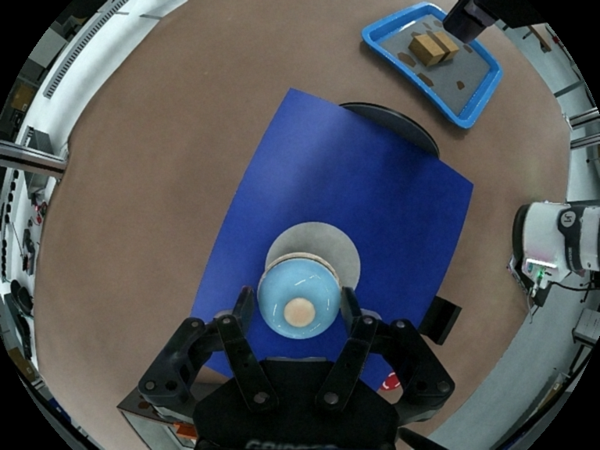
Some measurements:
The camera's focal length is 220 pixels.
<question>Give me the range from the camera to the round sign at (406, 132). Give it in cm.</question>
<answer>~17.7 cm</answer>
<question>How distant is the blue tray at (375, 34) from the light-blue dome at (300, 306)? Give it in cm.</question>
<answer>~46.6 cm</answer>
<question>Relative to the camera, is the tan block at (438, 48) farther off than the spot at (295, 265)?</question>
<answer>Yes</answer>
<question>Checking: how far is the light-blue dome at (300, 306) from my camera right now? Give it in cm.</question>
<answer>~12.6 cm</answer>
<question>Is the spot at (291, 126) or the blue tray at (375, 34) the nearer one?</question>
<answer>The spot at (291, 126)</answer>
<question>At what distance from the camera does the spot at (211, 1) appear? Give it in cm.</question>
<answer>~30.9 cm</answer>
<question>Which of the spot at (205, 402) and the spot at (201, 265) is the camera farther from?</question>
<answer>The spot at (201, 265)</answer>
